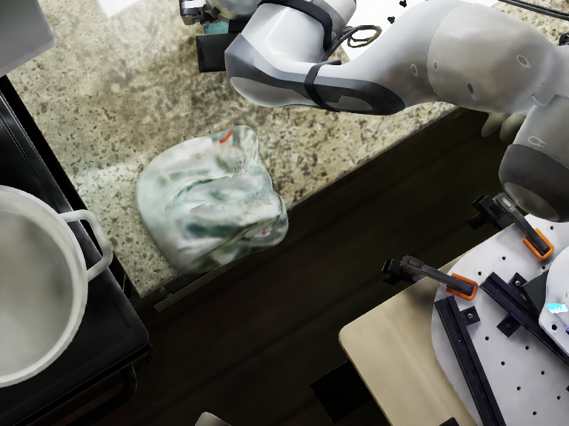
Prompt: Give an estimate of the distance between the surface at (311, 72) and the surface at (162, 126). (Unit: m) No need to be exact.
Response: The surface at (311, 72) and the surface at (162, 126) are 0.4 m apart.

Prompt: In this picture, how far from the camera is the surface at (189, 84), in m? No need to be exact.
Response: The depth at the surface at (189, 84) is 2.5 m.

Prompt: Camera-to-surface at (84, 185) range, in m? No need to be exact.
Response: The depth at the surface at (84, 185) is 2.5 m.

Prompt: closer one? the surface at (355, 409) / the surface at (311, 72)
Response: For the surface at (355, 409) versus the surface at (311, 72), closer to the camera is the surface at (311, 72).

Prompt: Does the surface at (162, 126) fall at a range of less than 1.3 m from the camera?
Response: No.

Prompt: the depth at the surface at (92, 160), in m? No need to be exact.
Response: From the viewpoint of this photo, the surface at (92, 160) is 2.5 m away.

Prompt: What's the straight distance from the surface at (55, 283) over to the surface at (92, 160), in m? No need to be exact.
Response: The 3D distance between the surface at (55, 283) and the surface at (92, 160) comes to 0.2 m.

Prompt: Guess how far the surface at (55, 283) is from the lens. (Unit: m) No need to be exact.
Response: The depth of the surface at (55, 283) is 2.4 m.

